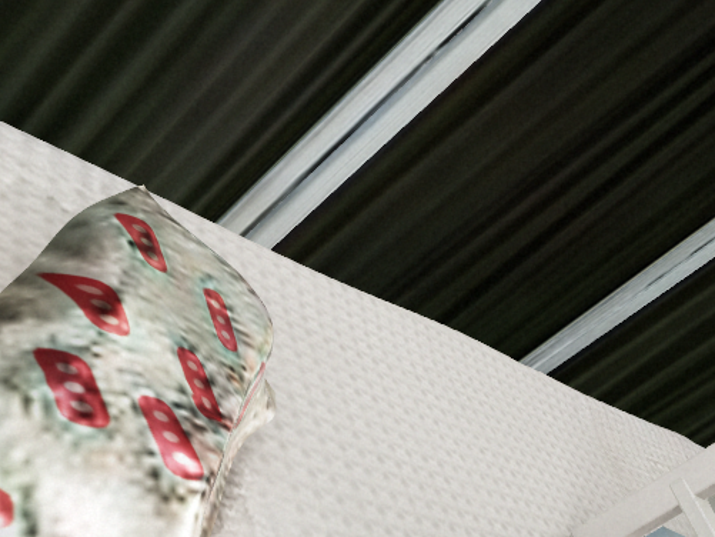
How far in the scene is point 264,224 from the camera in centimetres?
81.4

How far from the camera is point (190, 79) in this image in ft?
1.937

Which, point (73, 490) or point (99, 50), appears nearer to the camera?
point (73, 490)

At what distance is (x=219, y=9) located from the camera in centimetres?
54.6

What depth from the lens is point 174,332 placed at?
0.760ft

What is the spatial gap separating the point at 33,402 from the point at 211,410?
48mm

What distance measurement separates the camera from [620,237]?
3.202 ft

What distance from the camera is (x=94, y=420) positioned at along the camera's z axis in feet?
0.626

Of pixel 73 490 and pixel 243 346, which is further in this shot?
pixel 243 346

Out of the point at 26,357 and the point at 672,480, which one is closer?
the point at 26,357

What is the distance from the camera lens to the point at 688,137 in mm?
887

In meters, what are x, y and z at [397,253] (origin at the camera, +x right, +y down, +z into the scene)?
(0.041, -0.016, 0.903)

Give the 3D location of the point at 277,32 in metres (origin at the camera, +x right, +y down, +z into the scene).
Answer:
(-0.056, -0.165, 0.600)

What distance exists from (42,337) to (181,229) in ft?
0.266

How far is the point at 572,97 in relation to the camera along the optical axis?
2.652ft

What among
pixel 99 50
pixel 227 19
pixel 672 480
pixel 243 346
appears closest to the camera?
pixel 243 346

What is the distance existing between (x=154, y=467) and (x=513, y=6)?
1.979 feet

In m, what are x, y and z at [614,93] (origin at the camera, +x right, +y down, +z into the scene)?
(0.242, -0.165, 0.818)

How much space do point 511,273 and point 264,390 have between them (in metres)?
0.715

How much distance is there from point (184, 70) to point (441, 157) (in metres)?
0.313

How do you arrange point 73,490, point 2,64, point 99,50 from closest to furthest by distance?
point 73,490
point 2,64
point 99,50

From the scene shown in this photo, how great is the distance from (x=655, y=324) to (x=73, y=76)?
0.801 m

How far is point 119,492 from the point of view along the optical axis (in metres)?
0.183
